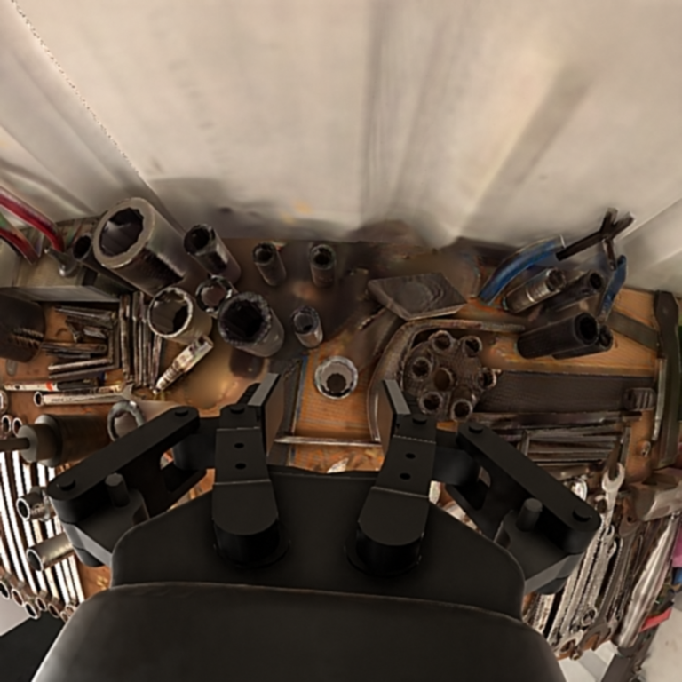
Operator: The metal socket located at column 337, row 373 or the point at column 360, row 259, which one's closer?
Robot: metal socket located at column 337, row 373
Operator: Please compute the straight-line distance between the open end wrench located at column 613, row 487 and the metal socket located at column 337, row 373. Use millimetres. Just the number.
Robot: 257
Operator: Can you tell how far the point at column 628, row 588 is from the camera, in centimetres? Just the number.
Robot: 19.3
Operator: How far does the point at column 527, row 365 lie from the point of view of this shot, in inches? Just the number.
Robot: 9.5
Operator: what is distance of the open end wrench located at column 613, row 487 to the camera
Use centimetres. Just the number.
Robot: 20.7
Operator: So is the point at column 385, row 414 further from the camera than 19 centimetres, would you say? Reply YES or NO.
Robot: NO
